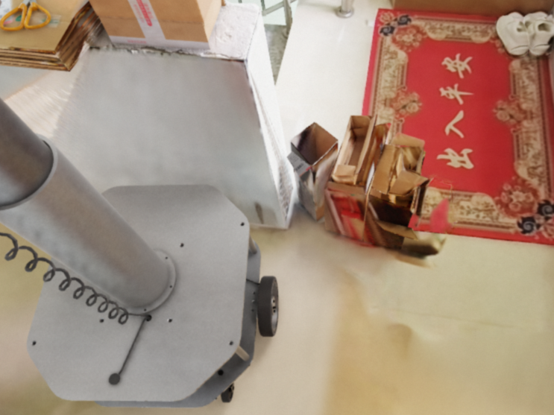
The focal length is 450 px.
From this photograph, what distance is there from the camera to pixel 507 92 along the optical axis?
1912 millimetres

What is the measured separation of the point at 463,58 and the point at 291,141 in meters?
1.10

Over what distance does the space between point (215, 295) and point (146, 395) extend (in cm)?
29.4

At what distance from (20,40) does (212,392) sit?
1014mm

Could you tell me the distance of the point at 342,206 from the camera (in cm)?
149.6

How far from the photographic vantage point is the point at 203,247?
132.6cm

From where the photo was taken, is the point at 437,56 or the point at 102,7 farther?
the point at 437,56

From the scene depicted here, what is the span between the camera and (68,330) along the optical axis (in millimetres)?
1260

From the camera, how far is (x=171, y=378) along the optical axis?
1.16 metres

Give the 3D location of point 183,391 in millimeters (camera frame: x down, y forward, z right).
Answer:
(459, 1144, -232)

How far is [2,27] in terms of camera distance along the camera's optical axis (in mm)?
1035

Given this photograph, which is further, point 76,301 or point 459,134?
point 459,134

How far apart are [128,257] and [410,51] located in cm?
164.5

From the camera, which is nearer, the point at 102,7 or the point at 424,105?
the point at 102,7

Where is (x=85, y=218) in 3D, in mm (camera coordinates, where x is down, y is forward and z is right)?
(22, 885, -358)

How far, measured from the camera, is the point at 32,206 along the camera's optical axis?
777mm

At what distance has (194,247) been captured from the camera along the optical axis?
1.33 meters
